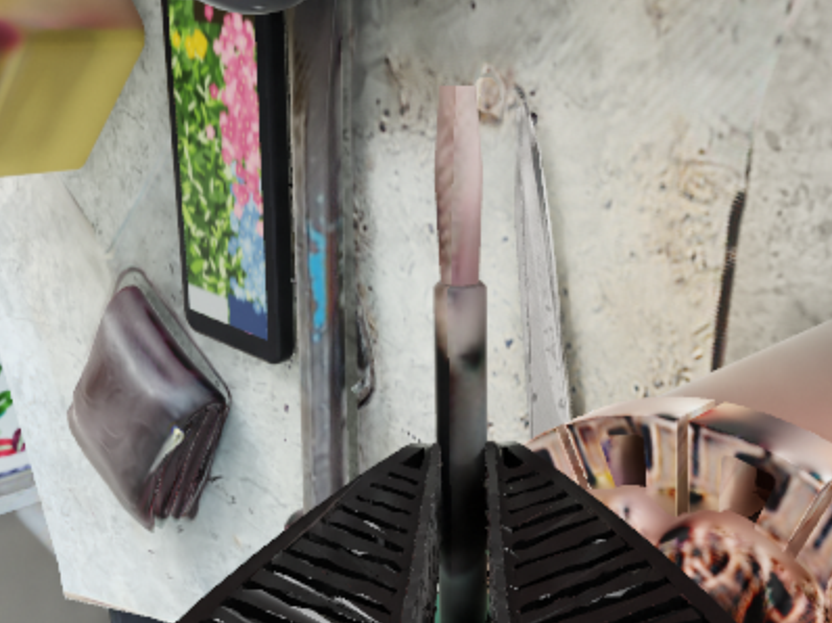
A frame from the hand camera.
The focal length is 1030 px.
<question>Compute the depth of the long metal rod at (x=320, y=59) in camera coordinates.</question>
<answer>The depth at the long metal rod at (x=320, y=59) is 39.3 centimeters.</answer>
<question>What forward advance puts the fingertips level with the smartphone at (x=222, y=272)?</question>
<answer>Along the tool axis, the smartphone at (x=222, y=272) sits beyond the tool tip by 30.3 centimeters.</answer>
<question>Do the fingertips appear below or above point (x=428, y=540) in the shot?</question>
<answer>In the shot, the fingertips are above point (x=428, y=540).</answer>
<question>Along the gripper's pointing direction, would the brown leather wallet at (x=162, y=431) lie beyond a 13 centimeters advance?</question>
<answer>yes</answer>
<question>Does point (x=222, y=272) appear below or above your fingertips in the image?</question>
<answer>In the image, point (x=222, y=272) is above the fingertips.</answer>
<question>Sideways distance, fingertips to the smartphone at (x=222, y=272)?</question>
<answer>The TCP must translate sideways to align with the smartphone at (x=222, y=272), by 12.4 centimeters left.</answer>
